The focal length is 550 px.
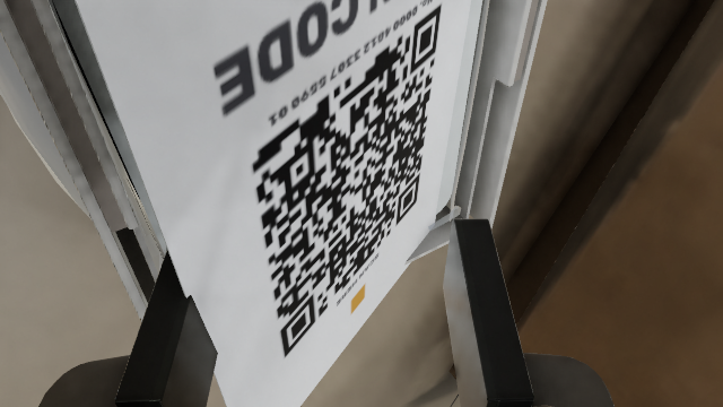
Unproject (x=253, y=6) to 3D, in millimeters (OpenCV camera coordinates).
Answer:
(-15, -27, 75)

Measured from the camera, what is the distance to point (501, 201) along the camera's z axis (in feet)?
1.164

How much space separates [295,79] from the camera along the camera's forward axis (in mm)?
90

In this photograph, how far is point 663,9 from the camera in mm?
321

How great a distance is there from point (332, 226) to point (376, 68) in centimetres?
3.8

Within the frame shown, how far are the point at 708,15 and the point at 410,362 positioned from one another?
0.999ft

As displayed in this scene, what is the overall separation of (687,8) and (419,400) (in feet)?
1.215

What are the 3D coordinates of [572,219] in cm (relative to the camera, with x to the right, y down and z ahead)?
(15.3, 1.2, 39.6)

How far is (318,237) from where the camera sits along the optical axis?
4.86 inches

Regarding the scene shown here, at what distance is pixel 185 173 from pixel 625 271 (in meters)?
0.290

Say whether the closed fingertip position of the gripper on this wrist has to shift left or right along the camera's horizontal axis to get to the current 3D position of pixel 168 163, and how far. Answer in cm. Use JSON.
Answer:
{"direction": "left", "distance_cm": 2.1}

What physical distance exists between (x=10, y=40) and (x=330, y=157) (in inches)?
2.27

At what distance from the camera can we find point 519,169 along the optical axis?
13.46 inches

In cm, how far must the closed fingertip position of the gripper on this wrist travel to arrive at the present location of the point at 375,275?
6.1

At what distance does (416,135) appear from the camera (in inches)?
5.89

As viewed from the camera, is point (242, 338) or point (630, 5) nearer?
point (242, 338)

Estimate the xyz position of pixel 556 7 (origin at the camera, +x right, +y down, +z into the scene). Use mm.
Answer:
(95, -96, 267)

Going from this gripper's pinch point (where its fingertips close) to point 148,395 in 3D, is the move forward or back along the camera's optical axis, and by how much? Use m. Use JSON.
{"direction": "back", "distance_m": 0.035}

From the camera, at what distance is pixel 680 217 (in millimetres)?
284

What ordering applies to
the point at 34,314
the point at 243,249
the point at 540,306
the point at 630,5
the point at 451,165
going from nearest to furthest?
the point at 243,249, the point at 451,165, the point at 34,314, the point at 630,5, the point at 540,306

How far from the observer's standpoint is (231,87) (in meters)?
0.078

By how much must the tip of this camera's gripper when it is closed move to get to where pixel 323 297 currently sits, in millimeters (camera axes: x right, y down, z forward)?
(-5, 16, 29)

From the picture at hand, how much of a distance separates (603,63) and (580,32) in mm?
42

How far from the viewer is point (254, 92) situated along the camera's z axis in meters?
0.083

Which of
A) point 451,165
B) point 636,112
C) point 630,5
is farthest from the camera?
point 636,112

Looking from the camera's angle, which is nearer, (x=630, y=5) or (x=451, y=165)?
(x=451, y=165)

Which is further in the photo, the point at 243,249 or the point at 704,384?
the point at 704,384
